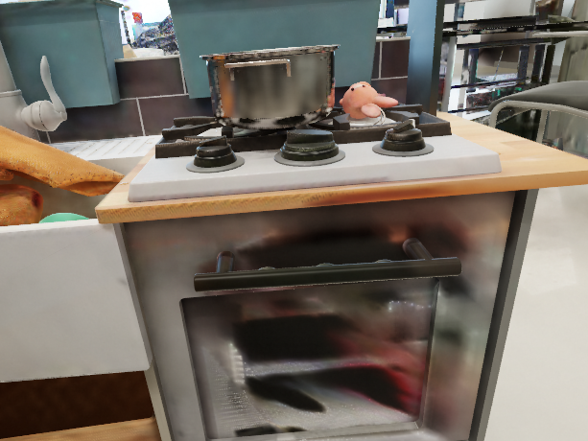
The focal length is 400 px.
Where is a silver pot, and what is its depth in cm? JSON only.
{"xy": [305, 90], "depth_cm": 33.2}
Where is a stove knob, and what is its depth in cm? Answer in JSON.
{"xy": [402, 139], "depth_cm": 32.3}
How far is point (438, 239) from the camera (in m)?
0.345
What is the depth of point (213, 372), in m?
0.406
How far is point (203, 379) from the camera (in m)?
0.409
